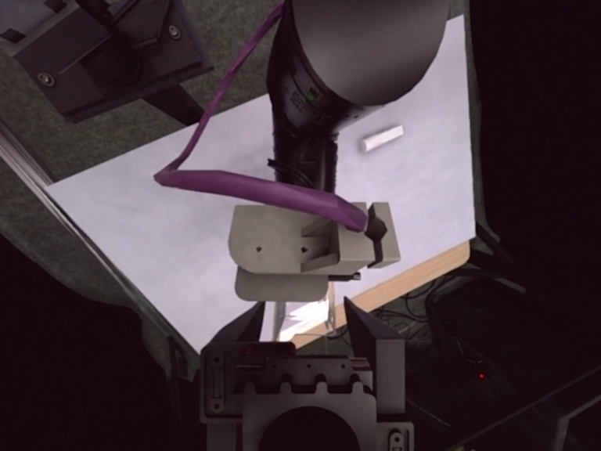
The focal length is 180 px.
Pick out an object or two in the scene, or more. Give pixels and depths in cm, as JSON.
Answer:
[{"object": "white tube bottle", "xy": [367, 143], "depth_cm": 34.2}]

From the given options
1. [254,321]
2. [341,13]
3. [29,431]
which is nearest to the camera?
[341,13]

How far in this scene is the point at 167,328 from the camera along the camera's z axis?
3.388ft

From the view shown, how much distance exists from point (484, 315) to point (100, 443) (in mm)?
2196

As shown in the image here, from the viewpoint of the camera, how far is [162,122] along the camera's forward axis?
30.74 inches

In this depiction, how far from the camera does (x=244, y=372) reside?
4.06 inches

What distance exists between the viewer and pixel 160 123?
780 mm

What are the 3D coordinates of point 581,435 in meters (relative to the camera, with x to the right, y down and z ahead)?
(1.277, 0.953, 0.802)

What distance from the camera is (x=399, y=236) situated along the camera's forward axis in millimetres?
451

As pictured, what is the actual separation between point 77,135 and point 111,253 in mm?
825

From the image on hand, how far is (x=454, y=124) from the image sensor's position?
393mm

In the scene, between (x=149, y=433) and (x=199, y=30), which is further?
(x=149, y=433)

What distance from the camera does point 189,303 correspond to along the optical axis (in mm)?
388

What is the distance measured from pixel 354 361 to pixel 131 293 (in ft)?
4.201

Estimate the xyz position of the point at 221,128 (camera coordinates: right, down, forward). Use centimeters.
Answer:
(-13.8, -16.8, 30.7)

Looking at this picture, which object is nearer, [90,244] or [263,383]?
[263,383]

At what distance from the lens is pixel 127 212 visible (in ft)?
1.033

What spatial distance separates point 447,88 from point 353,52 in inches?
18.77
